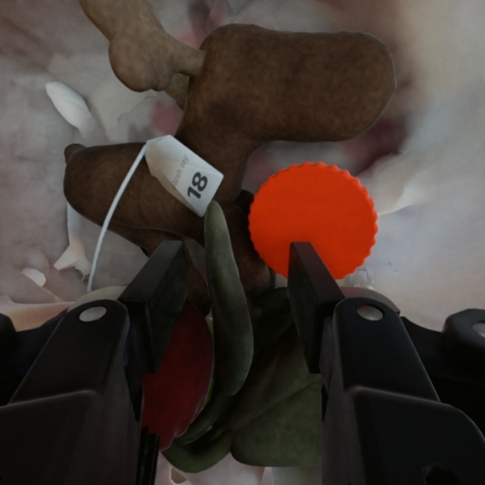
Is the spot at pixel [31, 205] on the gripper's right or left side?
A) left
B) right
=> A
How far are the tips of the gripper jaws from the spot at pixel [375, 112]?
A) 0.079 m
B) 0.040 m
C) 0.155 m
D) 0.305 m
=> A
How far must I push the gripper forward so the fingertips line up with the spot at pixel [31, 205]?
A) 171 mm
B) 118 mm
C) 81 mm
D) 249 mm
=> B
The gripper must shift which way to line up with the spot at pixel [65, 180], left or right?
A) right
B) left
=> B
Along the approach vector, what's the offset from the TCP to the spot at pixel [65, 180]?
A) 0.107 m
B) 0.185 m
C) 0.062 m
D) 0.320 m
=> C
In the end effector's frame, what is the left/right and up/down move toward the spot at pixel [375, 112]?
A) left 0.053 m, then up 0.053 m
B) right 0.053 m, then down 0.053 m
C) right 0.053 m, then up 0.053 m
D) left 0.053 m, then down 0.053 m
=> C
